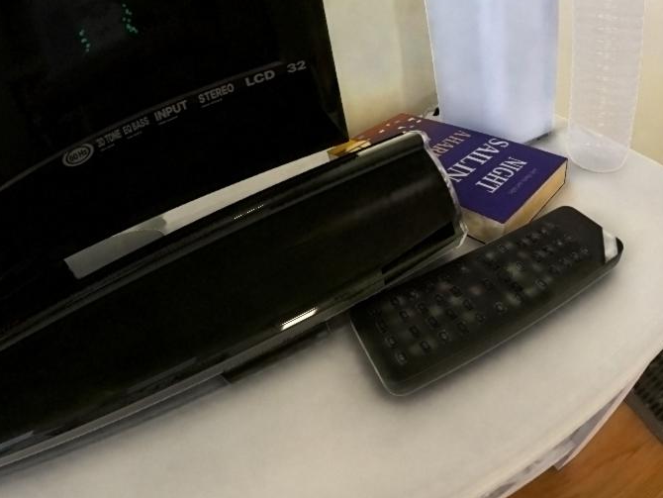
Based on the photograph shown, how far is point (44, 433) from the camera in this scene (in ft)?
0.509

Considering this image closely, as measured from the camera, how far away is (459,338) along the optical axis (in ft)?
0.540

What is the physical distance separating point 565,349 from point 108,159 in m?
0.331

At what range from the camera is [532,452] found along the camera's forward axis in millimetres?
137

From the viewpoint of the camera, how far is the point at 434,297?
185 millimetres

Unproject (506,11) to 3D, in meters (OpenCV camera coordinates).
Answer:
(0.131, -0.185, 0.228)

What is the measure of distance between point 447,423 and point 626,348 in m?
0.103

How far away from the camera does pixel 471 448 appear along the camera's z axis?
14.4 centimetres

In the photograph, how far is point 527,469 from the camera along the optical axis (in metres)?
0.475

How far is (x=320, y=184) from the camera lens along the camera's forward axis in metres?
0.188

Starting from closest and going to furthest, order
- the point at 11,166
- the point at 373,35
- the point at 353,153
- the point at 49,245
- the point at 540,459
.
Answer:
1. the point at 353,153
2. the point at 11,166
3. the point at 49,245
4. the point at 373,35
5. the point at 540,459

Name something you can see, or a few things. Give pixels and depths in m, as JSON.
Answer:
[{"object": "black remote control", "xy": [471, 320], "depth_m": 0.170}, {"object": "black soundbar", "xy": [95, 371], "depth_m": 0.161}, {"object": "clear plastic bottle", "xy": [603, 10], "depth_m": 0.174}]

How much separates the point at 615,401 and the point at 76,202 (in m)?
0.612

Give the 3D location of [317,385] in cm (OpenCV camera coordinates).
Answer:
(-0.9, 7.2, 19.1)

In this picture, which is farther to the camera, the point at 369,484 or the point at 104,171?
the point at 104,171

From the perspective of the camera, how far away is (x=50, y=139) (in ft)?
0.767

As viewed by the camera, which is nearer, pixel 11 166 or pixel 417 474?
pixel 417 474

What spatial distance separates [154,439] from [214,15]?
0.911 ft
